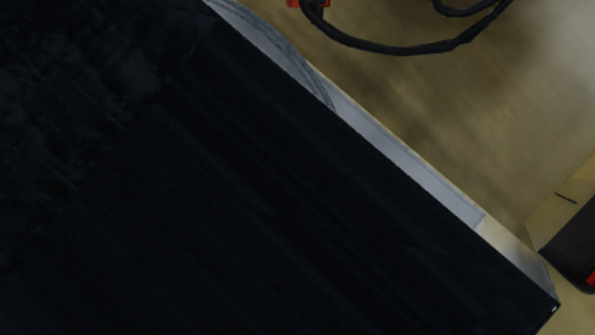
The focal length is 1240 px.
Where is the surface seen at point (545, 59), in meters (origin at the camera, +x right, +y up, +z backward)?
(0.151, 0.065, -0.752)

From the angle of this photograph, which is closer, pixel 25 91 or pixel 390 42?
pixel 25 91

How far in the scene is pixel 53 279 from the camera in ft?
1.599

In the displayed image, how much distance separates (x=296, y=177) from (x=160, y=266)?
64mm

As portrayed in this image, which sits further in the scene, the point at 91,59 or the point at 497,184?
the point at 497,184

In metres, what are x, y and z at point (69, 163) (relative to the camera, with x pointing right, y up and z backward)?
(-0.089, 0.002, -0.487)

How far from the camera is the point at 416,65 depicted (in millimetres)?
762

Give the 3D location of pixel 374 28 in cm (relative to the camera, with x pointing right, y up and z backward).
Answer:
(4.8, 8.6, -76.6)

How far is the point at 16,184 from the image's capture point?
1.608 ft

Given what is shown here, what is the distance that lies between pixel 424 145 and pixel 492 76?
2.32 inches

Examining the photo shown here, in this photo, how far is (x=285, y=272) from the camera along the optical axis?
47.2cm

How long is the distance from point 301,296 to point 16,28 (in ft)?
0.508

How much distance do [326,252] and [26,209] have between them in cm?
12.1

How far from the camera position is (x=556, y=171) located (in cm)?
74.9

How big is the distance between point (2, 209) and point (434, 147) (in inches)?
13.22

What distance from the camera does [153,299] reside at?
48.1 centimetres

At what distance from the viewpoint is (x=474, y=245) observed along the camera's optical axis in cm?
46.1

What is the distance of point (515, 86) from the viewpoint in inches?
29.66

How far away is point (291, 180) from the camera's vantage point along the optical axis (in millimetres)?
472
